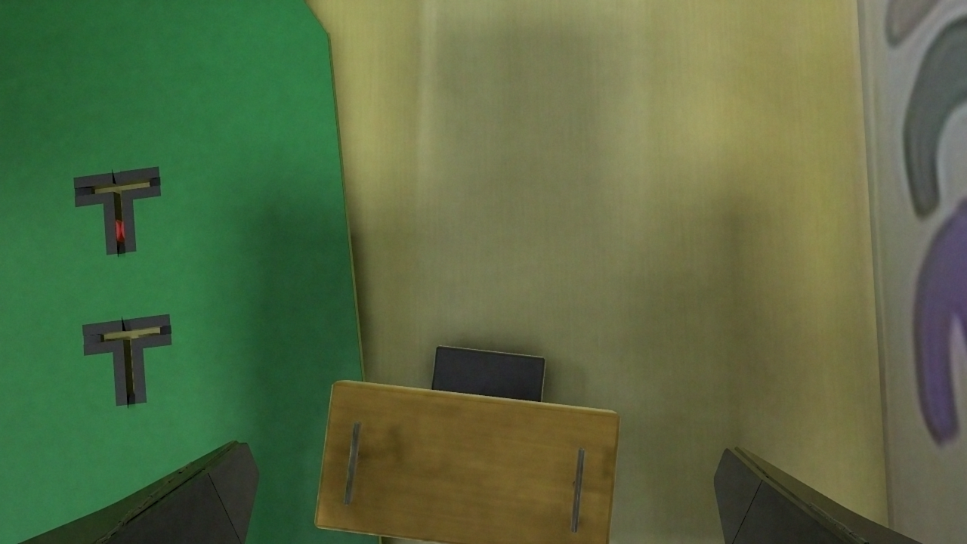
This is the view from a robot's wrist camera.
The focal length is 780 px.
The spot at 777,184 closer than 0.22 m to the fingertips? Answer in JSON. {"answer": true}
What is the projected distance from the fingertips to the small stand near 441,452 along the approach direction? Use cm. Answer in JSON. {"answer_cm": 0.9}
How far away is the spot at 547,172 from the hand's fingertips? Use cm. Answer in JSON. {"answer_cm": 10.9}
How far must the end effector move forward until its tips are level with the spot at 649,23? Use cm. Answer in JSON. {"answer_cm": 14.0}
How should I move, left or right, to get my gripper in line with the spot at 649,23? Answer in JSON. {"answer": "right"}
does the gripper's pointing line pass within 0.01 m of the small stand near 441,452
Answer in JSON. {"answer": false}
